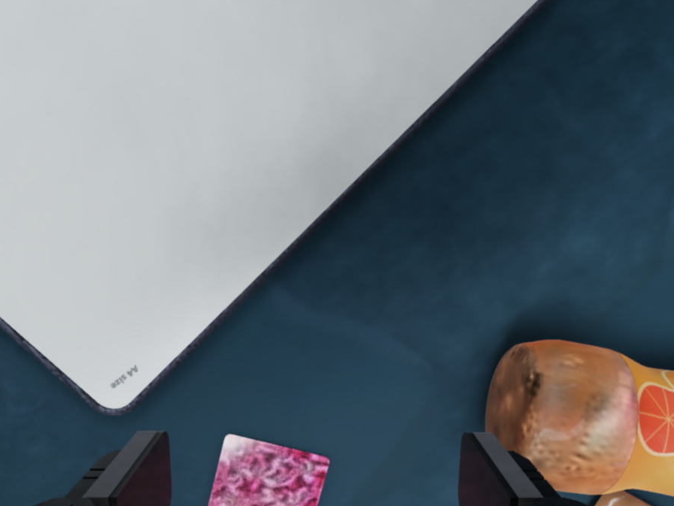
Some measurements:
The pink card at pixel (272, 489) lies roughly 6.1 inches from the fingertips.
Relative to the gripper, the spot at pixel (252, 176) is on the left.
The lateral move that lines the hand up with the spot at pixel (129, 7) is 3.1 inches left.
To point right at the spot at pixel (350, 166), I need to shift 0.6 inches right and 3.4 inches up.
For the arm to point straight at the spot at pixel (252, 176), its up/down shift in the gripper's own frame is 3.2 inches up.
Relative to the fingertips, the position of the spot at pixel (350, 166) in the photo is higher.
